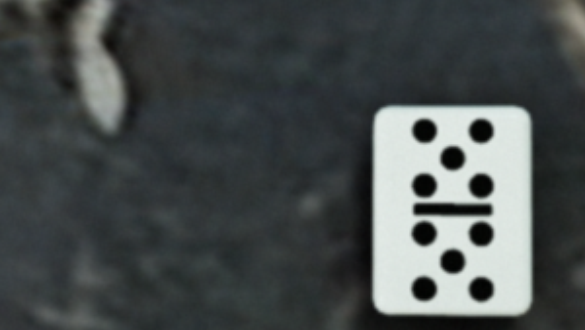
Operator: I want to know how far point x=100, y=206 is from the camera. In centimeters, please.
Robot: 19.2
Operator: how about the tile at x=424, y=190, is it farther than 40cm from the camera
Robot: no
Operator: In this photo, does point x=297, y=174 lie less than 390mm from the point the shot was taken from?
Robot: yes
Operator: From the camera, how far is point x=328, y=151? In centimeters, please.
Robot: 19.1
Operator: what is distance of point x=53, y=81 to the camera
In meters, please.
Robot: 0.194
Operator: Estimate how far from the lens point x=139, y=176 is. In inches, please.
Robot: 7.6
